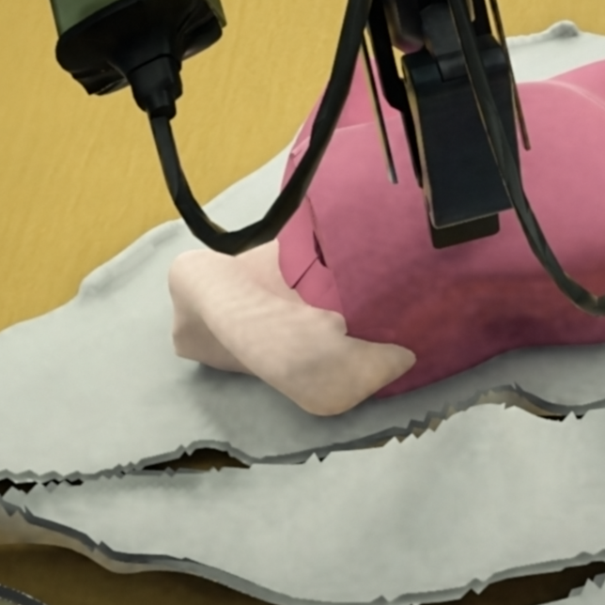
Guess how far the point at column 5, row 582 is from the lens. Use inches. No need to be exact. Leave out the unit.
27
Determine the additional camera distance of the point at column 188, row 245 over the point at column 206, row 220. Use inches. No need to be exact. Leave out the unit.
13
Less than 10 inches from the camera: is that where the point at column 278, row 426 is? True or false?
False
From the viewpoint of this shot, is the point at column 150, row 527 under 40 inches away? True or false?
True
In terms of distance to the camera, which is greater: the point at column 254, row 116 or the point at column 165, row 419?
point at column 254, row 116
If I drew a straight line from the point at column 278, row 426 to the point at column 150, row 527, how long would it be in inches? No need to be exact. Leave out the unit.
3
